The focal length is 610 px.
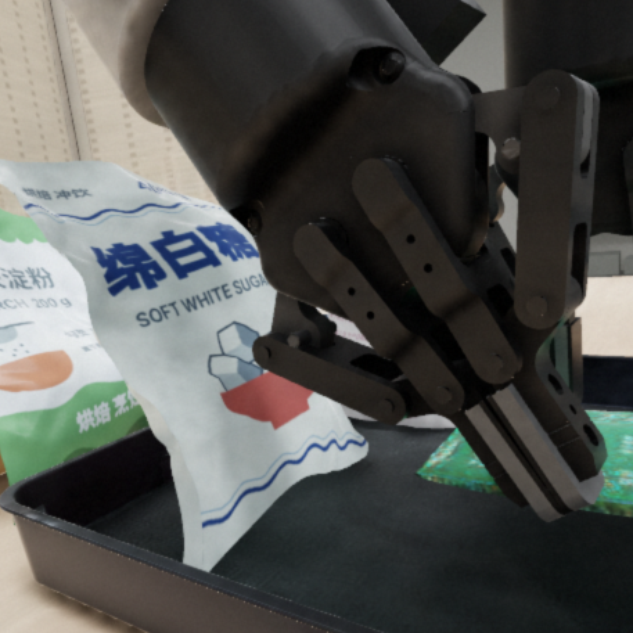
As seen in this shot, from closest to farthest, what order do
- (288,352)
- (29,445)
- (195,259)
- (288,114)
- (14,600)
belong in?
(288,114)
(288,352)
(14,600)
(195,259)
(29,445)

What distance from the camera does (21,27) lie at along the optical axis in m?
1.016

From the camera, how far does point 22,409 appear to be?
299 millimetres

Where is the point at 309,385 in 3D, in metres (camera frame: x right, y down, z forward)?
(-0.003, 0.023, 0.200)

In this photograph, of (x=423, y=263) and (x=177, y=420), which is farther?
(x=177, y=420)

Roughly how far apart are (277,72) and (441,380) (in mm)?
92

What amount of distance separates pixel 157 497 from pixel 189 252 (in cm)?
12.1

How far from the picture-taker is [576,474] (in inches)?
6.39

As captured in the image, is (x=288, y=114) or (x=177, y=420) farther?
(x=177, y=420)

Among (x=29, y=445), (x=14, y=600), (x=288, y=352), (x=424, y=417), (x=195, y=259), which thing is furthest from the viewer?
(x=424, y=417)

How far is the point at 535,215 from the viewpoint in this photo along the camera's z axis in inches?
6.03

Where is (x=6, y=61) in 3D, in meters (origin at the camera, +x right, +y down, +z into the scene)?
(-0.481, -0.391, 0.961)

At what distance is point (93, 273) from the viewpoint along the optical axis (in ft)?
0.762

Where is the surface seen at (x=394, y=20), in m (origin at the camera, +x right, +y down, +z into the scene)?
(0.020, -0.079, 0.175)

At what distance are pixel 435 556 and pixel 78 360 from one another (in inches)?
8.66

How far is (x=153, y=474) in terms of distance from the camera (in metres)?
0.303

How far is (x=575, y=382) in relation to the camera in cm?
26.7

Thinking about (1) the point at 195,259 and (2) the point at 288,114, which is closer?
(2) the point at 288,114

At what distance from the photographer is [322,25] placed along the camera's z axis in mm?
162

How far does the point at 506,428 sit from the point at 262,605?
0.266 ft

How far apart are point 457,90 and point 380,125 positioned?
22mm

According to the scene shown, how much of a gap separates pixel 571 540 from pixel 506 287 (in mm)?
112

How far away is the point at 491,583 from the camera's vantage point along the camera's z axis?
20.6cm
